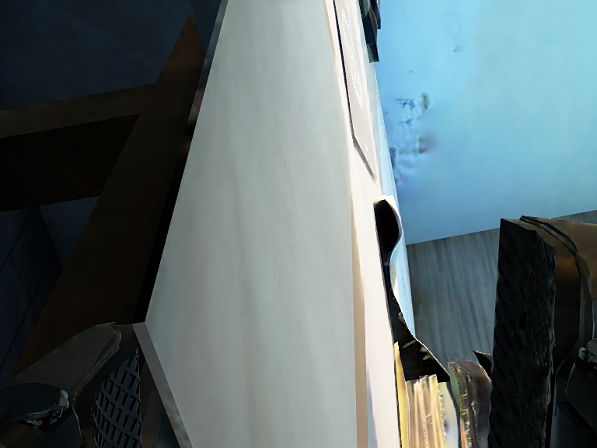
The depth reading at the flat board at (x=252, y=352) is 26 centimetres.
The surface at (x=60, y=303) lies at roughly 38 centimetres from the camera.
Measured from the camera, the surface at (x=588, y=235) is 10 centimetres away.
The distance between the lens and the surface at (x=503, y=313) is 11 centimetres.
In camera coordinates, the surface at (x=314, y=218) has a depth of 44 centimetres.
